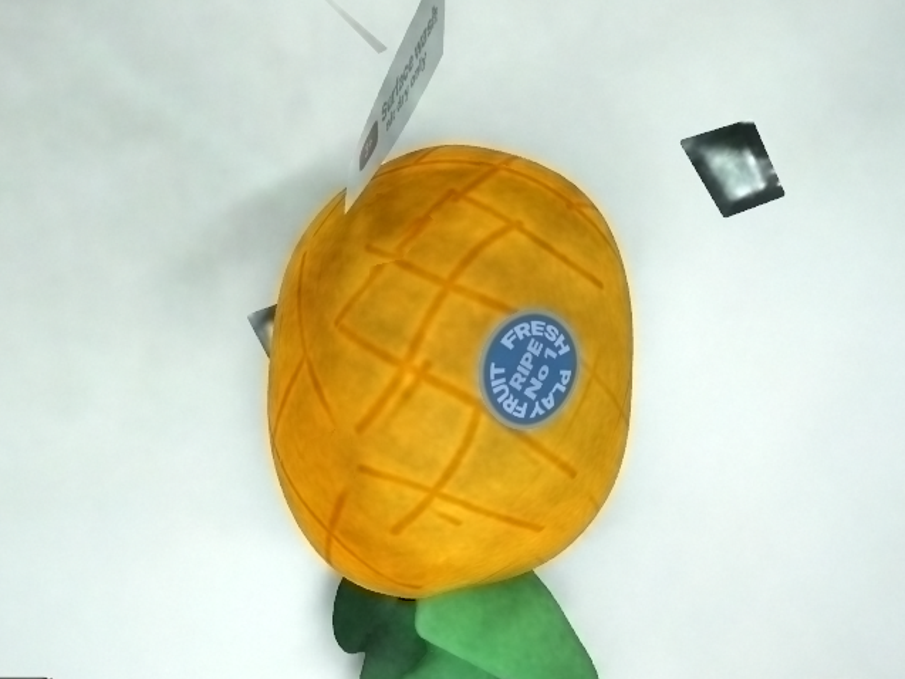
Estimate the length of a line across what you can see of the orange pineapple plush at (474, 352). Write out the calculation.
Physical size ≈ 7.2 cm
Opposite edges: (273, 331), (632, 369)
Apparent size = √((632 − 273)² + (369 − 331)²) = 361 px
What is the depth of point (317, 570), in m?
0.216
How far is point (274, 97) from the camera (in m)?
0.219
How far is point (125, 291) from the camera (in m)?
0.217
